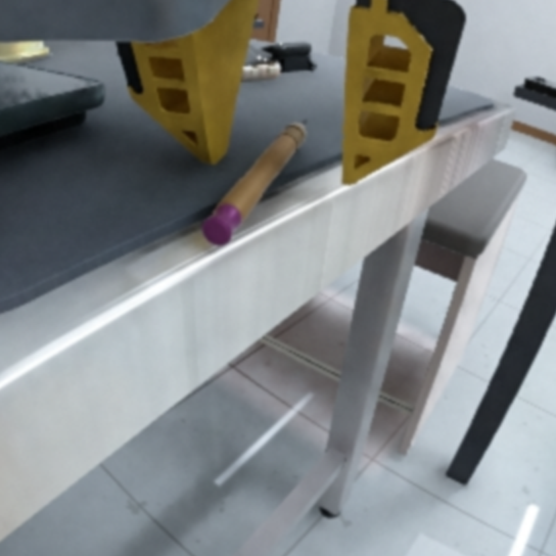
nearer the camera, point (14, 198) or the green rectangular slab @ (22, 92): Point (14, 198)
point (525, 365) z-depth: 22.0 inches
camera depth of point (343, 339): 40.1 inches
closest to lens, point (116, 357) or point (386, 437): Point (116, 357)
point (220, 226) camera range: 4.5 inches
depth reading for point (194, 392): 34.1 inches
